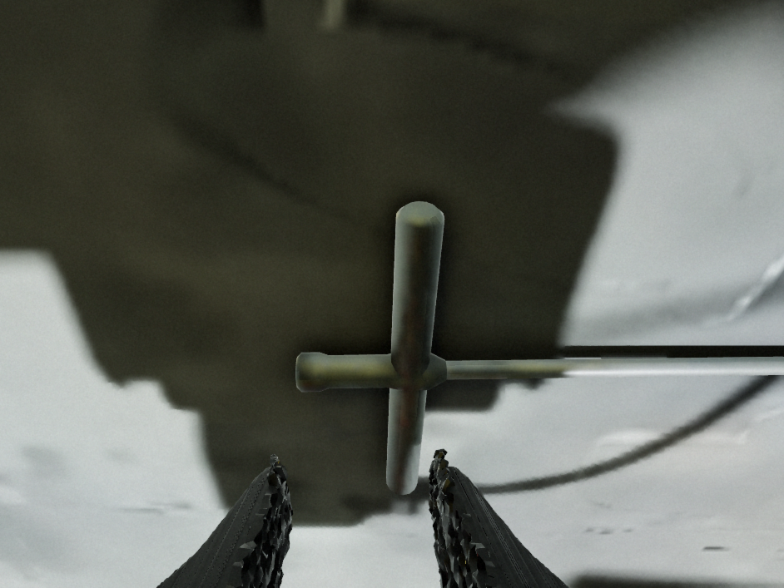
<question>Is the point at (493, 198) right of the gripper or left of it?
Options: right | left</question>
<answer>right</answer>
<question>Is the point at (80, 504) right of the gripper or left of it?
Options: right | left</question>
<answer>left</answer>
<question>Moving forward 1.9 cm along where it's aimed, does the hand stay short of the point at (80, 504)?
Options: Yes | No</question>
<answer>Yes</answer>
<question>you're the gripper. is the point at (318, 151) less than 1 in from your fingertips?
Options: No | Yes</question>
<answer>No</answer>
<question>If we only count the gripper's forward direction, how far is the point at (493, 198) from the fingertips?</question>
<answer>0.8 cm.</answer>
